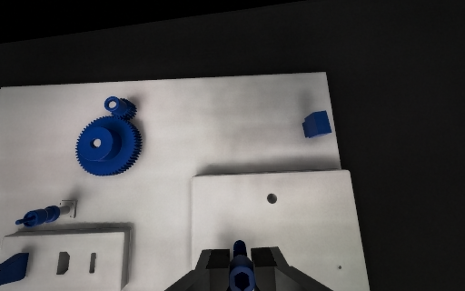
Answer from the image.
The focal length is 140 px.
Prompt: 0.03 metres forward along the gripper axis — would that still leave it short of the large blue round gear at (113, 130)? (Y/N)
Response: Y

Prompt: 0.04 metres forward along the gripper axis — would that still leave it short of the small blue gear at (127, 111)? (Y/N)
Response: Y

Prompt: Gripper needs to face the large blue round gear at (113, 130). What's the shift across and up/down (m)?
Response: Left by 0.127 metres, then up by 0.088 metres

Prompt: In this wrist-cam shot, is the small blue gear at (127, 111) right of the fingers? (Y/N)
Response: N

Prompt: The small blue gear at (127, 111) - up or down from the gripper axis in the wrist image?
Response: Up

